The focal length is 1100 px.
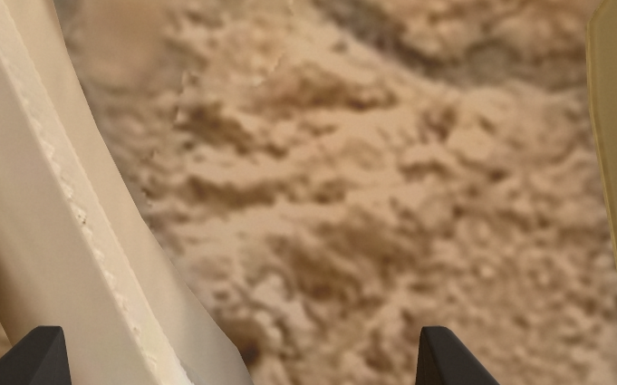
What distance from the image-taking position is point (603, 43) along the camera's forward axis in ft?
0.54

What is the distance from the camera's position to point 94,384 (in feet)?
0.55

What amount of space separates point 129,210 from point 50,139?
2.2 cm

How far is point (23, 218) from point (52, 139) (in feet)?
0.04

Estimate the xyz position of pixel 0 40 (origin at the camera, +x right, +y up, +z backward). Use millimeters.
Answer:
(-47, 23, -166)

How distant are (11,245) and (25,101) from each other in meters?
0.02

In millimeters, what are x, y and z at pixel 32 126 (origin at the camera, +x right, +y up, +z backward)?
(-42, 10, -165)

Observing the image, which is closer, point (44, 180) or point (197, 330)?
point (44, 180)

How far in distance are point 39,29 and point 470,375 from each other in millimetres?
105

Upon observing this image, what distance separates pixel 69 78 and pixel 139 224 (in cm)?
2.7

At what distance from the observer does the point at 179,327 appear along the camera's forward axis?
7.18 inches

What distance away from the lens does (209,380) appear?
18.5 centimetres

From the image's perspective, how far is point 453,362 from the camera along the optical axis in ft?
0.36

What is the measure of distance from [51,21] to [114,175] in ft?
0.10

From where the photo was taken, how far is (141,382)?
0.17 meters

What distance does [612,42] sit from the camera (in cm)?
16.3

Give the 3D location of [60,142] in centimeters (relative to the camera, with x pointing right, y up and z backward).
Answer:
(-3.9, 0.8, -17.0)

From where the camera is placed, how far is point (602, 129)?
0.17 meters

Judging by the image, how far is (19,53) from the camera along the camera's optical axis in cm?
17.0
